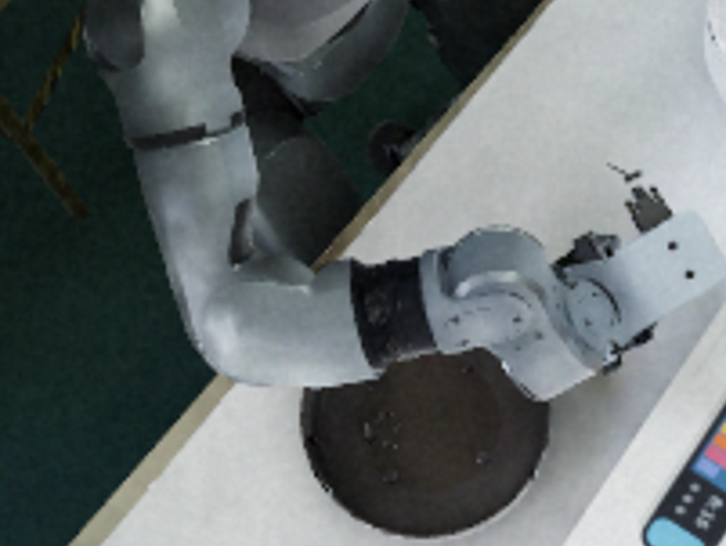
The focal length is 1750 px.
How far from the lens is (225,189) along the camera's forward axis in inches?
38.33

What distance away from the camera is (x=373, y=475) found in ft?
4.049

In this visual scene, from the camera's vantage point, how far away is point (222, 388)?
50.41 inches

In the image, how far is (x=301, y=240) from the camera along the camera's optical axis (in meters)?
1.366

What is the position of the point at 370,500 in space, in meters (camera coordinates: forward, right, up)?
(1.229, 0.005, -0.160)

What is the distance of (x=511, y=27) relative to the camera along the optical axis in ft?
4.718

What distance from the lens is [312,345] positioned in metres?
0.979

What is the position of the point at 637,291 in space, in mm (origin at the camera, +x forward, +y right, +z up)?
(1051, 165, -11)

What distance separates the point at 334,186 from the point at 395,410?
0.694 ft

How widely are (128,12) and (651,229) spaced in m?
0.338

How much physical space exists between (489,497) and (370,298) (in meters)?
0.292

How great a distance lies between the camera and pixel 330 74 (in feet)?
4.326

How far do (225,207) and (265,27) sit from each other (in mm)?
144

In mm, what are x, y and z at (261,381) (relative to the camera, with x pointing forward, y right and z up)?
(998, -57, -62)

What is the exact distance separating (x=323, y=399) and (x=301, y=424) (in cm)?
4.1

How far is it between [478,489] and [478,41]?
1.312 ft

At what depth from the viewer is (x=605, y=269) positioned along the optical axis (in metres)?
1.059

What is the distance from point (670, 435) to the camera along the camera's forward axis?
1.117 meters
